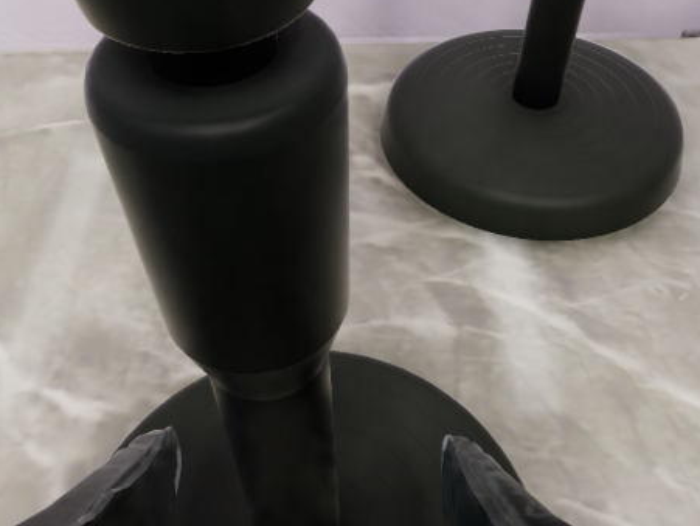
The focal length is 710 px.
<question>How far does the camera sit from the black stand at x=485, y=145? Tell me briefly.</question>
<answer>The z-distance from the camera to the black stand at x=485, y=145 is 248mm.</answer>
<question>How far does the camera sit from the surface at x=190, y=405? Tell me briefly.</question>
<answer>The z-distance from the camera to the surface at x=190, y=405 is 184mm.</answer>
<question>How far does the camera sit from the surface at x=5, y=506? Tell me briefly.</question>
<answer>The z-distance from the camera to the surface at x=5, y=506 is 185mm.</answer>
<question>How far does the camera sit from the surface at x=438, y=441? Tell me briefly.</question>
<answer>The z-distance from the camera to the surface at x=438, y=441 is 177mm.</answer>
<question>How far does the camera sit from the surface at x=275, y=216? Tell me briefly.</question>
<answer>The z-distance from the camera to the surface at x=275, y=216 is 65mm.</answer>
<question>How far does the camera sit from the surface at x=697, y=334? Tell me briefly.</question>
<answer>The z-distance from the camera to the surface at x=697, y=334 is 218mm.</answer>
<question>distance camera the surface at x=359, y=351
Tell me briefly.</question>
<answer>Along the camera's viewing axis, the surface at x=359, y=351 is 215mm out.</answer>
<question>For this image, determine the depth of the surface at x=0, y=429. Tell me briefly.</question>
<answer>The surface at x=0, y=429 appears at a camera distance of 199mm.</answer>
